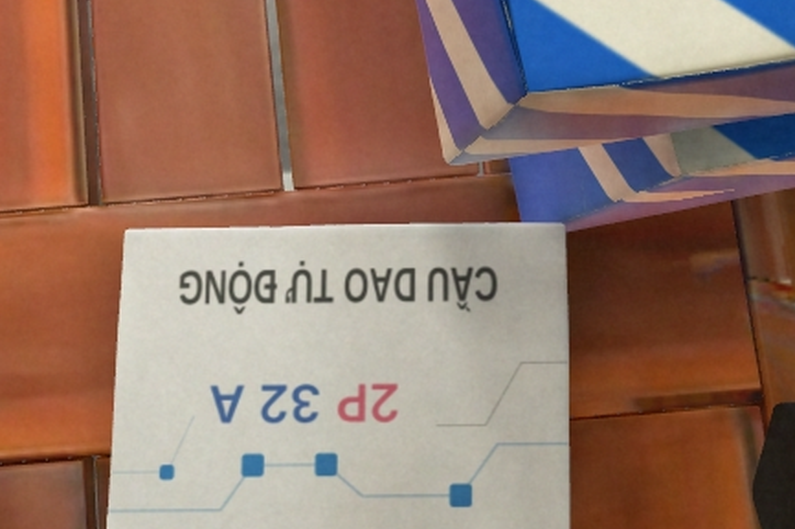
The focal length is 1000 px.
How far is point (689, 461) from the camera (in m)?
0.198
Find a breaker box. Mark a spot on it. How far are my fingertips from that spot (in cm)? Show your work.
Where the fingertips would meet: at (306, 453), depth ~ 10.7 cm
Breaker box: at (333, 430), depth ~ 16.4 cm
Forward = object depth - fingertip depth = 16.4 - 10.7 = 5.7 cm
Right of the fingertips ~ 0.3 cm
Down from the fingertips ~ 1.5 cm
Straight-line distance = sqrt(forward**2 + right**2 + down**2) = sqrt(5.7**2 + 0.3**2 + 1.5**2) = 5.9 cm
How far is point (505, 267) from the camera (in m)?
0.169
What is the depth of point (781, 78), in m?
0.082
